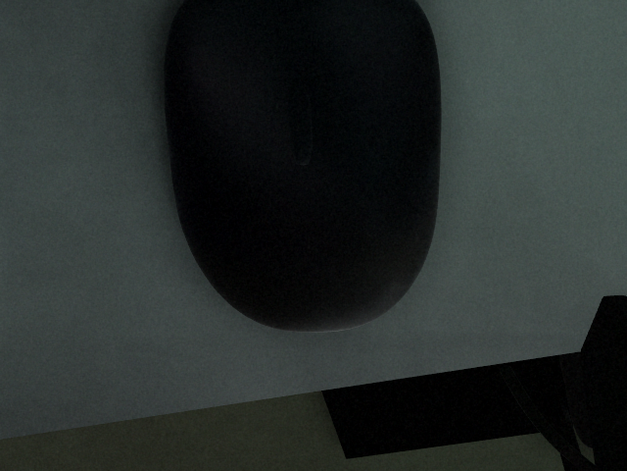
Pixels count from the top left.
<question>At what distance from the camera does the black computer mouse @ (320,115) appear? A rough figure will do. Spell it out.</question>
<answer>seventeen centimetres</answer>
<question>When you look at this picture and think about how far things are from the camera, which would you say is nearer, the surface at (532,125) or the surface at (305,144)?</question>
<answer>the surface at (305,144)</answer>
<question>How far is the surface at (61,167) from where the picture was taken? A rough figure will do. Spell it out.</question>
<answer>twenty-one centimetres</answer>
